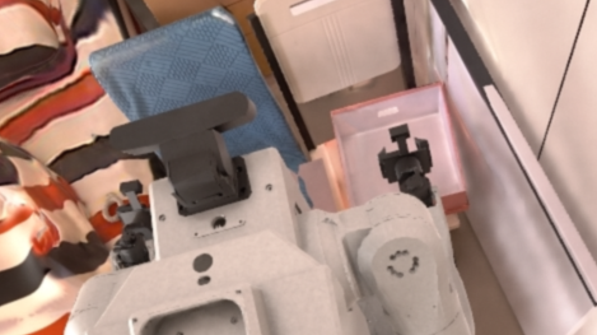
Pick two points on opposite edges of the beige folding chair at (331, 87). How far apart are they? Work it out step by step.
True size ≈ 34.3 cm
Endpoints: (288, 108), (410, 52)
Apparent size = √((410 − 288)² + (108 − 52)²) = 134 px
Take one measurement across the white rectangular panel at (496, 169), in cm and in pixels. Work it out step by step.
True size ≈ 85.5 cm
Endpoints: (425, 26), (577, 330)
Apparent size = √((577 − 425)² + (330 − 26)²) = 340 px
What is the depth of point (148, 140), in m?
0.683
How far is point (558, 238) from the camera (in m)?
1.125
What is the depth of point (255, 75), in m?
1.360
